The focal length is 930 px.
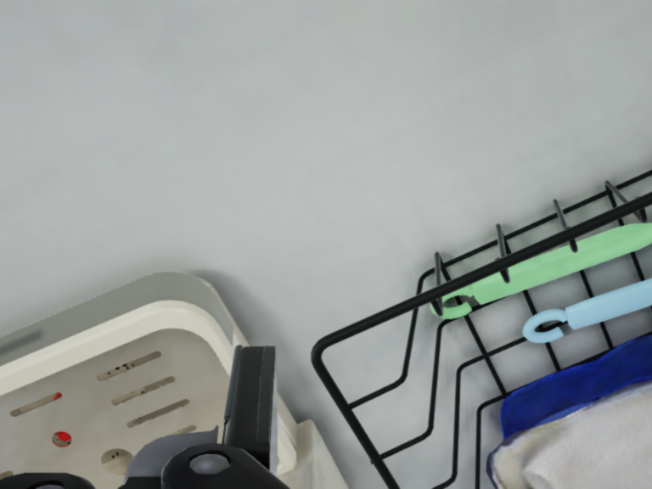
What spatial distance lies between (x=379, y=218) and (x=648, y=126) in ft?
0.429

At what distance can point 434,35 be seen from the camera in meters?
0.401

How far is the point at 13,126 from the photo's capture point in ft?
1.343

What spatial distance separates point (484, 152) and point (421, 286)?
69mm

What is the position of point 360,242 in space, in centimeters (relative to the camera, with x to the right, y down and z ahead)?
(1.6, -0.1, 44.4)

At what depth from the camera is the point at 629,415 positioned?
0.450m

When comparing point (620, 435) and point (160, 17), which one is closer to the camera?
point (160, 17)

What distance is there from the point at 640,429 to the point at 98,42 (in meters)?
0.311

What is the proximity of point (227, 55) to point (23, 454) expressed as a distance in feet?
0.677

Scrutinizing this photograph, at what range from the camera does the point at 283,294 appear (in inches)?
17.91

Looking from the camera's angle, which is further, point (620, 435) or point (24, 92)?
point (620, 435)

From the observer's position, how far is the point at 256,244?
1.449 ft

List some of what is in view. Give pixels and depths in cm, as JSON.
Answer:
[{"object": "black wire rack", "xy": [640, 213], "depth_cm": 35.6}, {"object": "drip tray", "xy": [14, 352], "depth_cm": 41.9}]

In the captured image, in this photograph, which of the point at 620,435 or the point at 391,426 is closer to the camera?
the point at 620,435

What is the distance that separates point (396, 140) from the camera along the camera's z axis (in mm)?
422

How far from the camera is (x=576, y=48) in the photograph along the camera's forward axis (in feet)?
1.334

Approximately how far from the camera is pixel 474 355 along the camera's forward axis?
47.7 cm

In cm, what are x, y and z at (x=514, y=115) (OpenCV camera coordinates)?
(8.5, -5.8, 41.9)
